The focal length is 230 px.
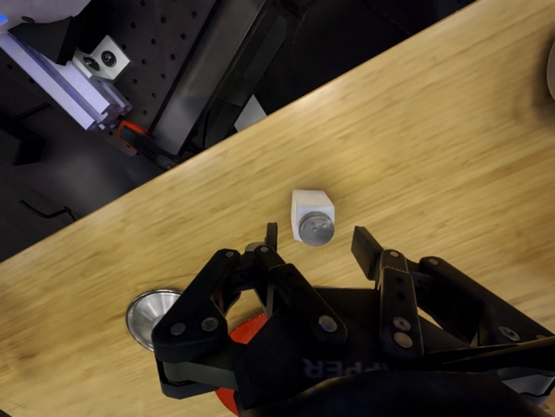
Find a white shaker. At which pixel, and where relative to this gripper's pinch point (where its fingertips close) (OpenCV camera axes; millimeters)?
(313, 230), offset (2, 0, 11)

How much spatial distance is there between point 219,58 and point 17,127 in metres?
0.28

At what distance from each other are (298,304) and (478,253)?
30.6 cm

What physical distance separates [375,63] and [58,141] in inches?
16.29

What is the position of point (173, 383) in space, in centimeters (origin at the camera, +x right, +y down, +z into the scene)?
(-3.5, 5.9, 7.7)

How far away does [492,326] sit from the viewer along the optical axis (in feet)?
0.27

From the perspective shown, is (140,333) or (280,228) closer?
(280,228)

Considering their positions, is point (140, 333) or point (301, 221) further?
point (140, 333)

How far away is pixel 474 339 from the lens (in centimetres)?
9.1

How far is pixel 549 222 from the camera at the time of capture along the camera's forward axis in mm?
262

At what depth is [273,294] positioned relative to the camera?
0.10 m

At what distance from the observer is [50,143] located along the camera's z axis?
1.048ft

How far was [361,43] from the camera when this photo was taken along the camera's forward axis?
0.90 m

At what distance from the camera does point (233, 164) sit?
9.35 inches

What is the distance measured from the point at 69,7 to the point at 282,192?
0.837 ft

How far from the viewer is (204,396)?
371 mm

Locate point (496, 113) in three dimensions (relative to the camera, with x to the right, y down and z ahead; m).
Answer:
(0.212, -0.092, 0.221)

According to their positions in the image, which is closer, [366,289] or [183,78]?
[366,289]
